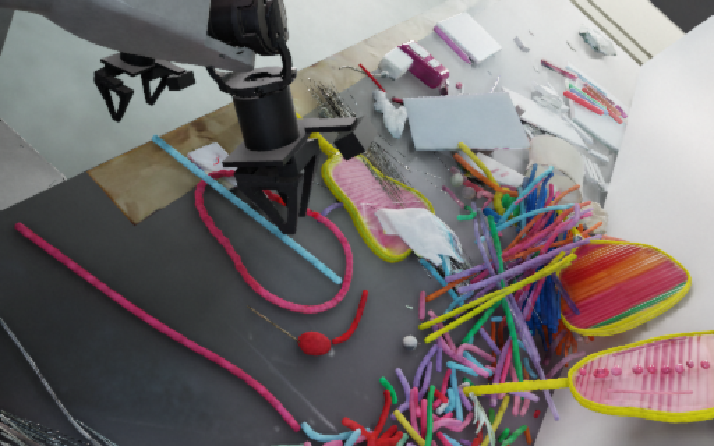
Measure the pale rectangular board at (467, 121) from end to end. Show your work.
True size ~ 18.1 cm
Opposite edges: (408, 123), (520, 120)
Size in the image = sqrt((520 - 408)**2 + (123 - 120)**2) = 112 px
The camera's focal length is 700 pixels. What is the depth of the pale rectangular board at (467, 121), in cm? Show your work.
Depth = focal length * true size / size in the image = 700 * 18.1 / 112 = 113.1 cm
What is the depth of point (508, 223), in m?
0.982
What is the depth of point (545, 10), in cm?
197.9
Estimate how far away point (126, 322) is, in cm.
60.7
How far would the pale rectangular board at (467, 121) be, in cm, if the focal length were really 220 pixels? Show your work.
Depth = focal length * true size / size in the image = 220 * 18.1 / 112 = 35.6 cm
